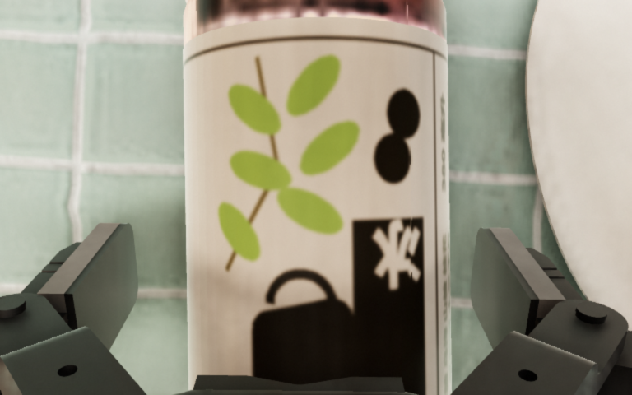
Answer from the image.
What's the left-right and up-down distance between where the gripper is pointing and the spot at (597, 181)? Answer in a sentence.
Answer: You'd go 85 millimetres right and 11 millimetres up.
Looking at this photo, what's the depth of the spot at (559, 233)? Tell me briefly.
Answer: Roughly 164 millimetres.
Sideways distance, fingertips to the spot at (559, 233)? Tell me briefly.
Answer: Around 71 millimetres right.
the 3d offset from hand to the spot at (462, 43) in hand frame
Answer in a sentence.
Answer: Shift 47 millimetres right, 48 millimetres up and 42 millimetres forward.
Question for the scene: gripper goes 50 millimetres ahead in its facing direction — is the spot at (597, 181) still beyond it? (Y/N)
Answer: N
